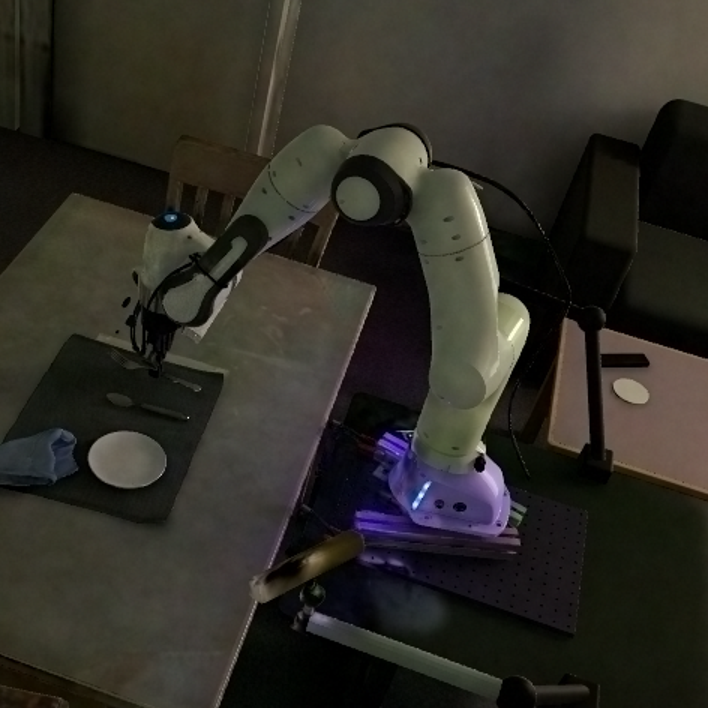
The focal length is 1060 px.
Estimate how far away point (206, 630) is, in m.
1.696
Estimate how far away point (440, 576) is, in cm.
186.8
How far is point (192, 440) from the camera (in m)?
1.988
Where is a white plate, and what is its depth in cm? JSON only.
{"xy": [123, 459], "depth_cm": 192.6}
